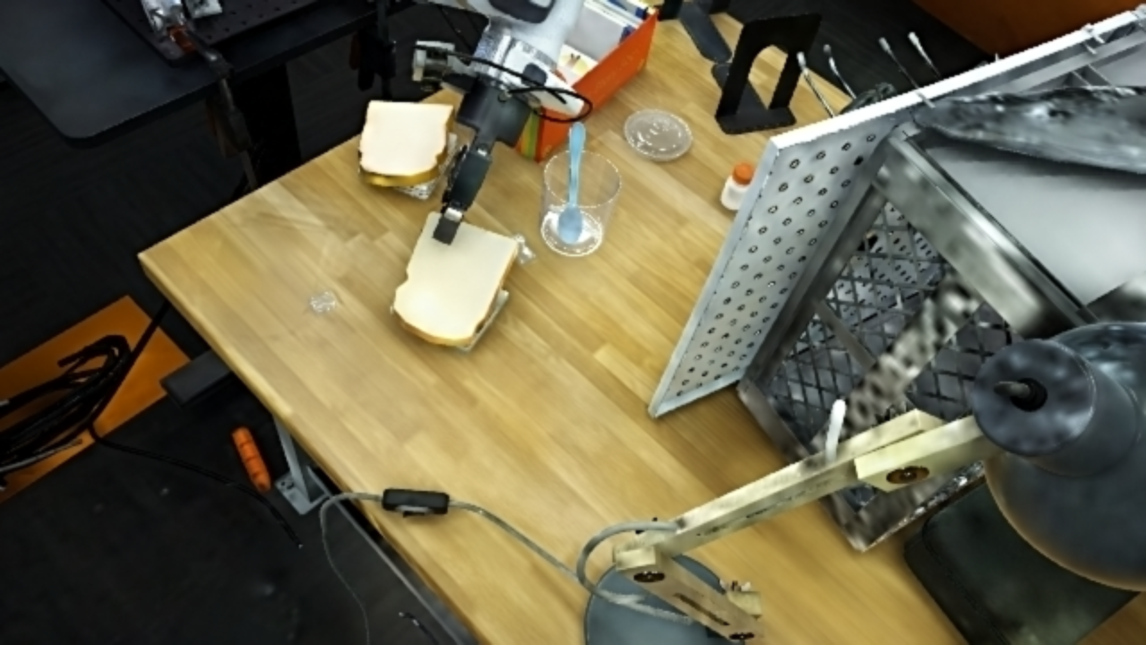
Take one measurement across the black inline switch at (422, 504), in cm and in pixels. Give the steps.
Physical span ≈ 6.2 cm
Endpoints: (381, 501), (447, 506)
Span in the image = sqrt((447 - 381)^2 + (506 - 501)^2) = 66 px
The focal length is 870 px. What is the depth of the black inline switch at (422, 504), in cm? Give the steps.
Distance from the camera = focal length * physical span / span in the image = 870 * 6.2 / 66 = 81.7 cm
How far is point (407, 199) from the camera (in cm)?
105.8
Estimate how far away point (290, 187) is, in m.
1.04
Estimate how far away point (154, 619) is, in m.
1.44
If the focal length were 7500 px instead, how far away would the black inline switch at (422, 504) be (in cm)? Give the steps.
Distance from the camera = focal length * physical span / span in the image = 7500 * 6.2 / 66 = 704.5 cm
